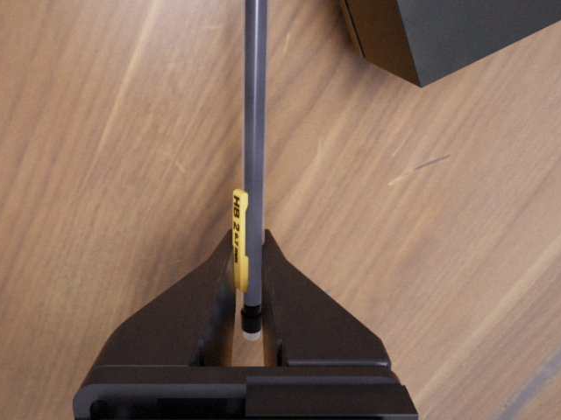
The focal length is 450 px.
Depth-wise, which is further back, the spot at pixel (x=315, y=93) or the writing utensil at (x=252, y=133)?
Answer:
The spot at pixel (x=315, y=93)
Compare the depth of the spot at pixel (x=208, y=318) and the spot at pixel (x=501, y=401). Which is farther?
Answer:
The spot at pixel (x=501, y=401)
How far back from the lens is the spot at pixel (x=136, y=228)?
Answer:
254 mm
